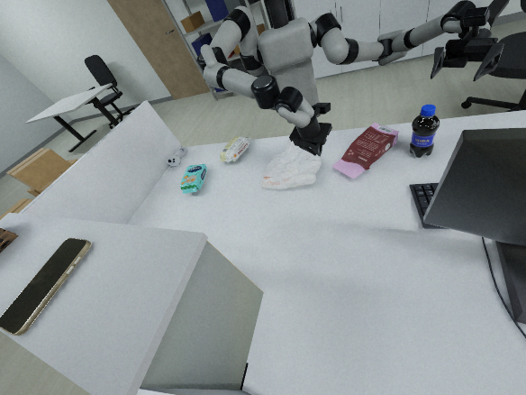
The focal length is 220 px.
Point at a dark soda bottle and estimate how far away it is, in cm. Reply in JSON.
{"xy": [426, 139], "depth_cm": 59.9}
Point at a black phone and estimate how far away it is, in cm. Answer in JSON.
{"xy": [39, 285], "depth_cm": 35.7}
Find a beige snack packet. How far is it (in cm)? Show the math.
Pixel: (234, 149)
Edge pixels: (223, 161), (245, 137)
Span in pixels = sqrt((245 - 223)^2 + (161 - 137)^2) = 33 px
Real span: about 14.2 cm
Distance = focal length * real span / span in pixels = 220 * 14.2 / 33 = 94.7 cm
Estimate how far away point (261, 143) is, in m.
0.97
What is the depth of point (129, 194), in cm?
91.5
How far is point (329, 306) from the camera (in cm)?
47.4
